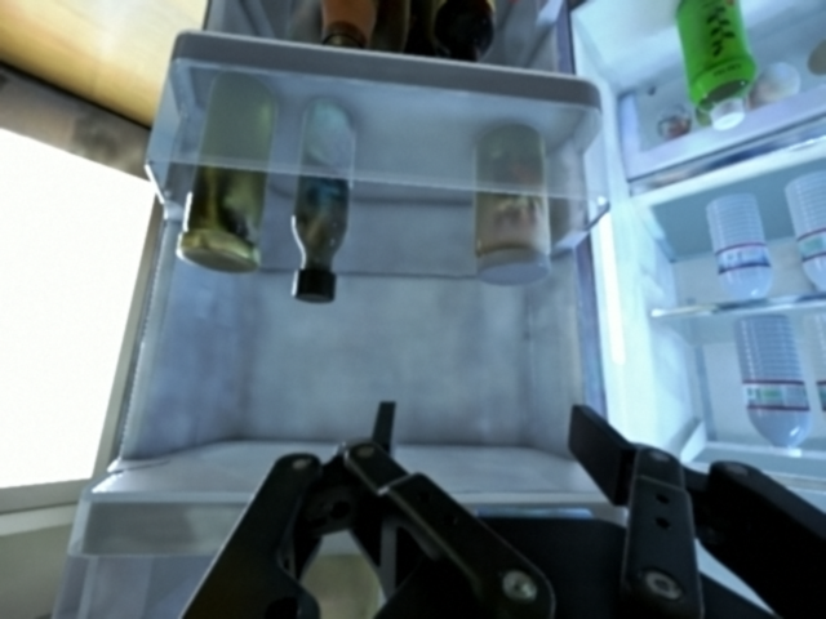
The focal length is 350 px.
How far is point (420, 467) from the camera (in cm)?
26.6
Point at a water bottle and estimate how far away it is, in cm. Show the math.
Position in the image: (778, 378)
Edge pixels: (759, 314), (787, 455)
Apparent size = √((787 − 759)² + (455 − 314)²) = 144 px
Actual size ≈ 19.3 cm
Depth = focal length × actual size ÷ apparent size = 350 × 19.3 ÷ 144 = 46.9 cm
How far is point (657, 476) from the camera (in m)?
0.099
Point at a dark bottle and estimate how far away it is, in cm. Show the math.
Position in the image: (316, 214)
Edge pixels: (292, 220), (348, 226)
Apparent size = √((348 − 292)² + (226 − 220)²) = 56 px
Actual size ≈ 4.1 cm
Depth = focal length × actual size ÷ apparent size = 350 × 4.1 ÷ 56 = 25.6 cm
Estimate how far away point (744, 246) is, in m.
0.564
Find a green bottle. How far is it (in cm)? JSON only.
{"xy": [720, 58], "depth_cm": 43.3}
